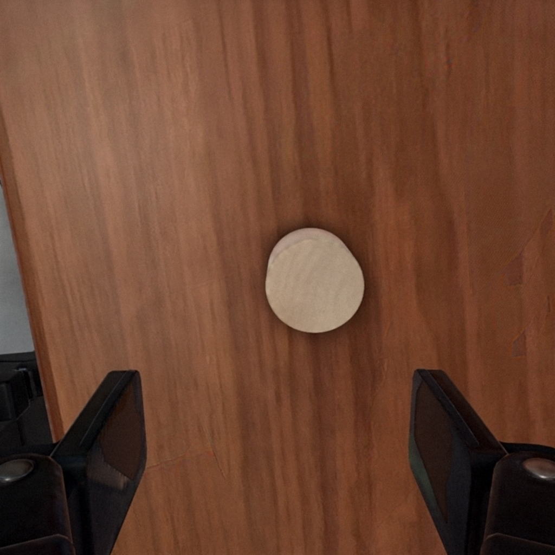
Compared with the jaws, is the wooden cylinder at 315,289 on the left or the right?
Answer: Right
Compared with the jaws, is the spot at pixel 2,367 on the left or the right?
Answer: Left
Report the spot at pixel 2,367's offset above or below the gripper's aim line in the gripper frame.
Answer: 2.4 inches down
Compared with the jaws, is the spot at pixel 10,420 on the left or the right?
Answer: Left
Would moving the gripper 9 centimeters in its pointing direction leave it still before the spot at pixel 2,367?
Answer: Yes
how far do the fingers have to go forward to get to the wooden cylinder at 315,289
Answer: 2.0 inches
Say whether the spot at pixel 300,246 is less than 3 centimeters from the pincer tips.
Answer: No
